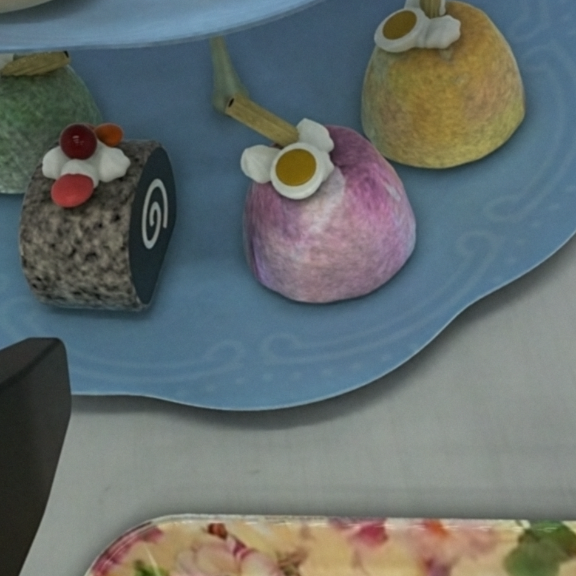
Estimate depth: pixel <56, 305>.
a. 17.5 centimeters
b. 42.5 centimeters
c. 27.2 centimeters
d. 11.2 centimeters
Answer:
c
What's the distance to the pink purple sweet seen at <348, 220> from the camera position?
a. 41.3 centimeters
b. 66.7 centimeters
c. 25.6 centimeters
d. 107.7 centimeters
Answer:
c
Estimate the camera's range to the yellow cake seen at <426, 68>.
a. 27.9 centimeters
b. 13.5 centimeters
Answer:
a
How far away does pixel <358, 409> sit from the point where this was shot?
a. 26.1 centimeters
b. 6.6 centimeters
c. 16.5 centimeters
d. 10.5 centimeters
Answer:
a
